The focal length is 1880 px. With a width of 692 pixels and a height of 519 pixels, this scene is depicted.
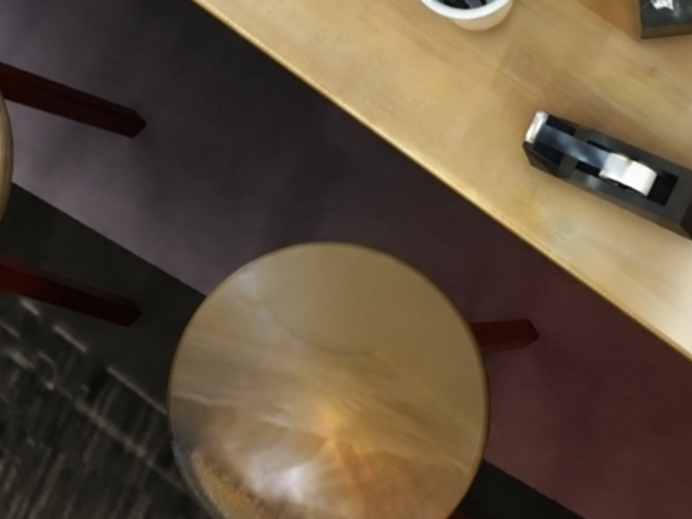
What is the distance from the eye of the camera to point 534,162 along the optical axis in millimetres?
1513

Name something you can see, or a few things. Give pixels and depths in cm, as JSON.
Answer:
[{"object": "black tape dispenser", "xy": [632, 170], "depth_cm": 148.0}]

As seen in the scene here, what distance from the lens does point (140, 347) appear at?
8.439 feet

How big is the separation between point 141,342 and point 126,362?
0.116ft

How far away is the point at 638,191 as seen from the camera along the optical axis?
150.3cm

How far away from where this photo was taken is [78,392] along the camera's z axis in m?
2.579

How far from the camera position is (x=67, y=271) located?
102.14 inches

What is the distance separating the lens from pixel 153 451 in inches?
100.73

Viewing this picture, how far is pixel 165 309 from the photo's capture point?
2.571m

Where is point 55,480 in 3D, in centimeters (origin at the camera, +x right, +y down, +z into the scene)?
(-40.1, 30.6, 257.4)

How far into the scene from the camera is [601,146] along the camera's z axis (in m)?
1.508

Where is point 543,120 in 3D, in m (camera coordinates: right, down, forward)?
(0.154, -0.109, 1.486)

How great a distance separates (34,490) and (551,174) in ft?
4.174
